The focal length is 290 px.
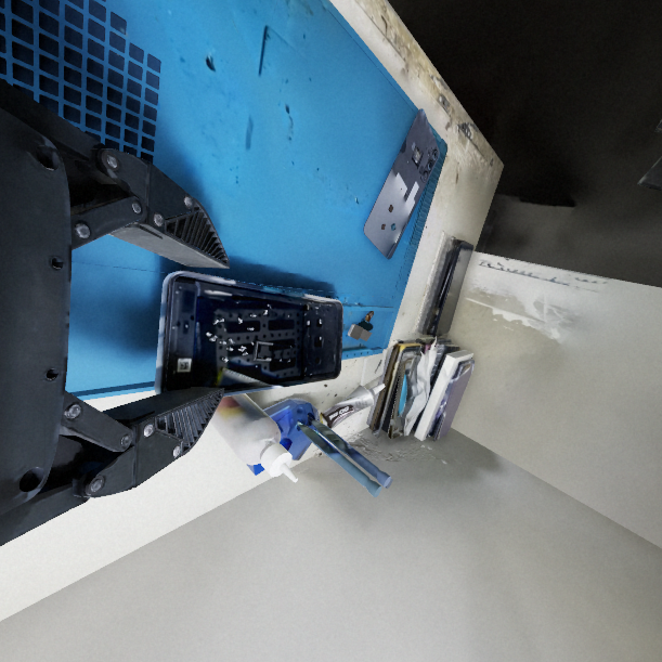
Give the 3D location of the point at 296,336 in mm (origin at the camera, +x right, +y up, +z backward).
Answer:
(-28, -4, -248)

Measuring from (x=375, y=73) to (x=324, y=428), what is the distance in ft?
1.101

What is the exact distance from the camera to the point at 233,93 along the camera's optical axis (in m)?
0.188

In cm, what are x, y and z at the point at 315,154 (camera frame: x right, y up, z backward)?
(-1.1, 14.9, -24.4)

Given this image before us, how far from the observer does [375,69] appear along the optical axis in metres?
0.256

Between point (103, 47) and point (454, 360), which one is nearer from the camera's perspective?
point (103, 47)

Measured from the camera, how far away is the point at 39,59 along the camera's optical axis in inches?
5.29

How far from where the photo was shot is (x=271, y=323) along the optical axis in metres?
0.227

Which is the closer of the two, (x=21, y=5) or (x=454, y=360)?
(x=21, y=5)

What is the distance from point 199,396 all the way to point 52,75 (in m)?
0.163

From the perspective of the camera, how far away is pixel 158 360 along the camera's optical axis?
16.6 centimetres

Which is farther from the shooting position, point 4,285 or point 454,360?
point 454,360

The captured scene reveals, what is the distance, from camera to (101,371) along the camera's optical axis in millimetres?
191

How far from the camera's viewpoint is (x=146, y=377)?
211 millimetres

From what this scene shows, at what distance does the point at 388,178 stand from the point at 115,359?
0.297 meters

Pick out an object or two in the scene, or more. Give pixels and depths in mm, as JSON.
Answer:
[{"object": "grey phone back cover", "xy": [414, 159], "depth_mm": 330}, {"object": "silver glue tube", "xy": [363, 399], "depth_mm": 401}]

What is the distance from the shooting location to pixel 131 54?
0.502 feet

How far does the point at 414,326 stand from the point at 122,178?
44.5 cm
